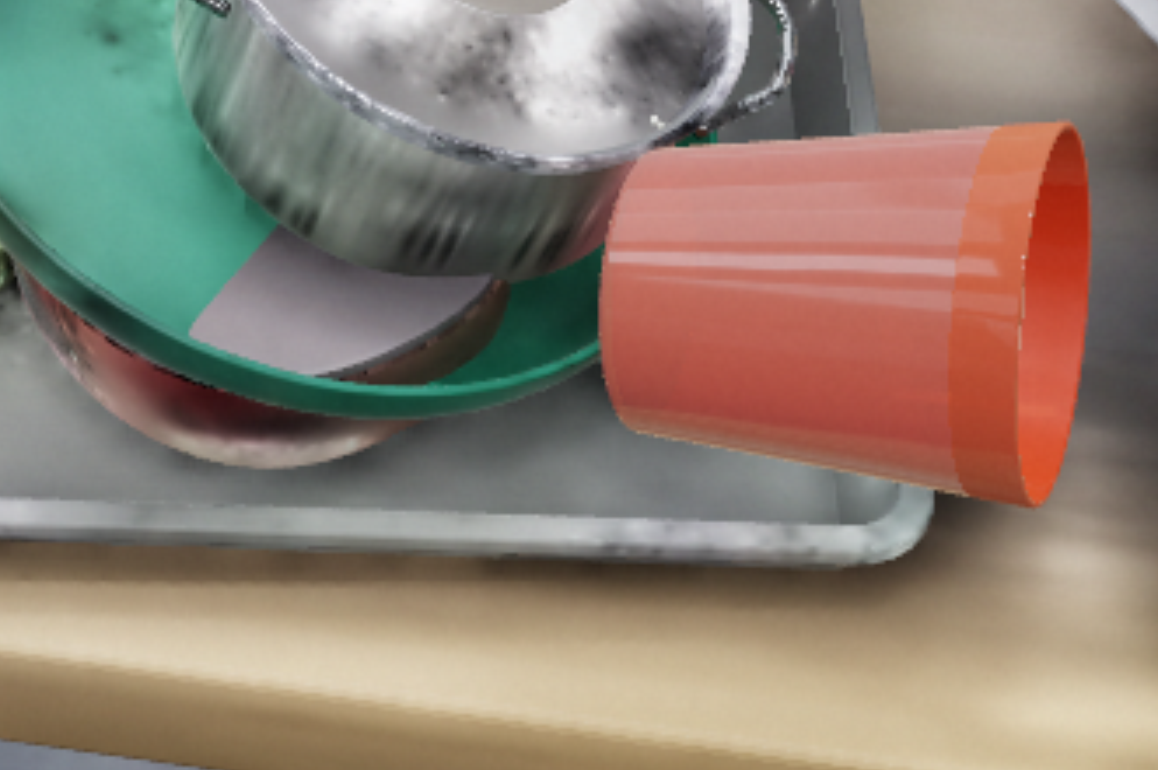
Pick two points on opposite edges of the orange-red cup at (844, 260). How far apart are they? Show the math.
Actual size ≈ 6.5 cm
Endpoints: (844, 136), (844, 471)
Apparent size = 471 - 136 = 335 px
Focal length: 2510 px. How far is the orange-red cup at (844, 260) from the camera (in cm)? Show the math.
Depth = focal length * actual size / apparent size = 2510 * 6.5 / 335 = 48.7 cm
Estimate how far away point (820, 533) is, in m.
0.503
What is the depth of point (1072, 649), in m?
0.513
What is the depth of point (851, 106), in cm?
59.6
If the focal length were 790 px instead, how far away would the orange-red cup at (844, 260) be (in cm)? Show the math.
Depth = focal length * actual size / apparent size = 790 * 6.5 / 335 = 15.3 cm
